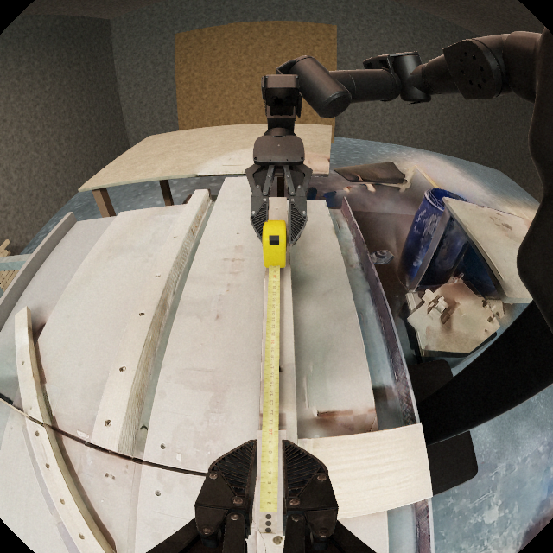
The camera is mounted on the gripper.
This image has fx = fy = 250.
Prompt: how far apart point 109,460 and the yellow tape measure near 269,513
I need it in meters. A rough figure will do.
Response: About 0.20 meters apart.

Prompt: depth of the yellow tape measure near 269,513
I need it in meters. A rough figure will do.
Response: 0.15 meters, roughly.

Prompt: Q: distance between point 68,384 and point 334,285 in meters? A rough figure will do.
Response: About 0.45 meters.

